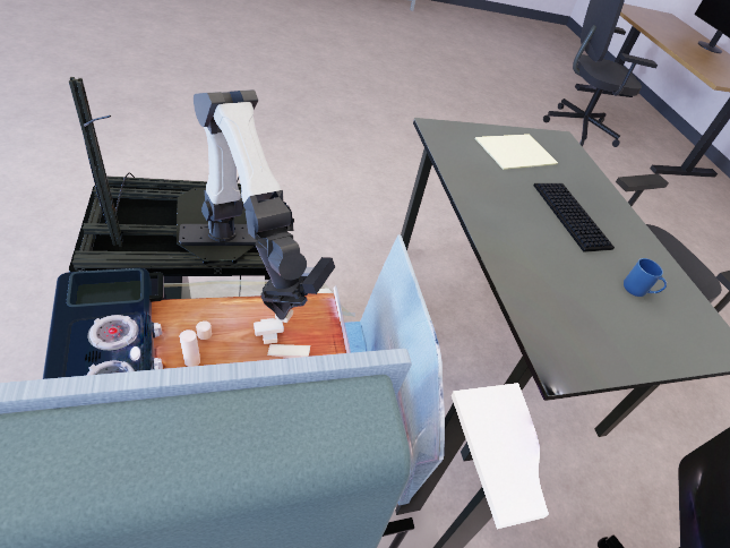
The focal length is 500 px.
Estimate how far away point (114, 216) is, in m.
1.206
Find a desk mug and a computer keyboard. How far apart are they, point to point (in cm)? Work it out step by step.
Desk mug: at (645, 281), depth ~ 149.9 cm
Computer keyboard: at (563, 200), depth ~ 179.1 cm
Gap across the image ~ 34.1 cm
Depth gap = 179.1 - 149.9 = 29.2 cm
Total distance = sqrt(gap across the image**2 + depth gap**2) = sqrt(34.1**2 + 29.2**2) = 44.9 cm
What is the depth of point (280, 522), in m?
0.709
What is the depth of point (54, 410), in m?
0.644
